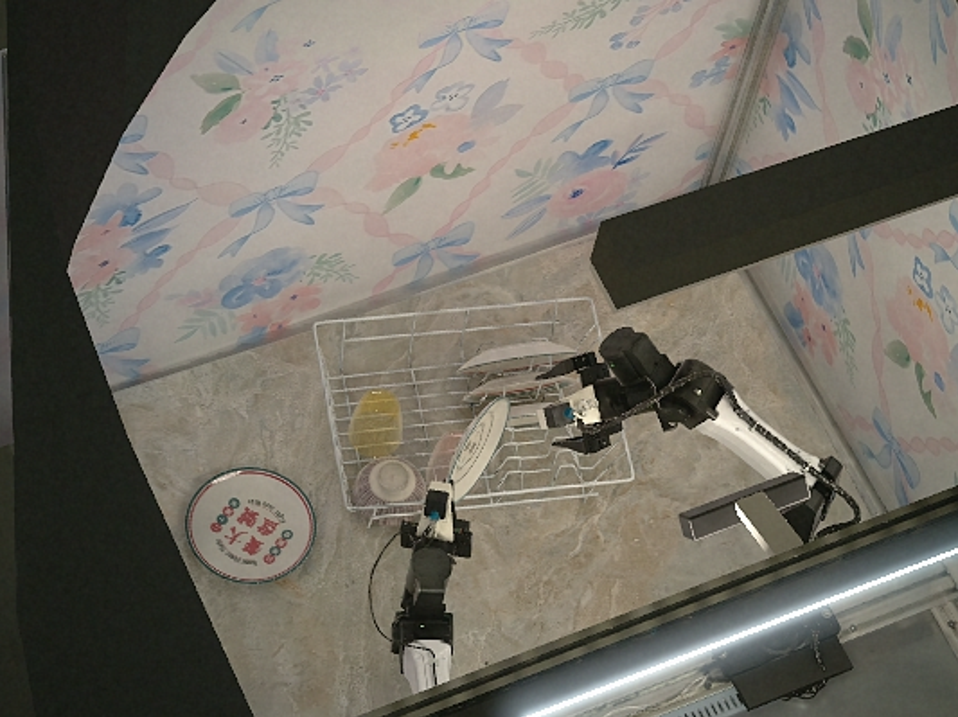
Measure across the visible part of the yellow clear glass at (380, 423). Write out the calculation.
Physical size ≈ 8.0 cm
Edge pixels: (350, 423), (402, 423)
Size in pixels = 402 - 350 = 52 px
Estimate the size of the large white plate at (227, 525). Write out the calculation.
Physical size ≈ 19.7 cm
Edge pixels: (185, 525), (316, 525)
Size in pixels = 316 - 185 = 131 px
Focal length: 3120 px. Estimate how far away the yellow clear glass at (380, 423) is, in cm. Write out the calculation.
Distance from the camera = focal length · physical size / size in pixels = 3120 · 8.0 / 52 = 480.0 cm
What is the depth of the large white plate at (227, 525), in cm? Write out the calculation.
Distance from the camera = focal length · physical size / size in pixels = 3120 · 19.7 / 131 = 469.2 cm
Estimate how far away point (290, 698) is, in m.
4.588
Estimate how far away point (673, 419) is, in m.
4.310
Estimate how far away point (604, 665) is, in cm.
365.6
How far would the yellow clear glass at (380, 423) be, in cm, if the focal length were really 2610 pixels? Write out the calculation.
Distance from the camera = focal length · physical size / size in pixels = 2610 · 8.0 / 52 = 401.5 cm
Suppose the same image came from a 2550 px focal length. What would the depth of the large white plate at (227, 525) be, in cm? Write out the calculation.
Distance from the camera = focal length · physical size / size in pixels = 2550 · 19.7 / 131 = 383.5 cm
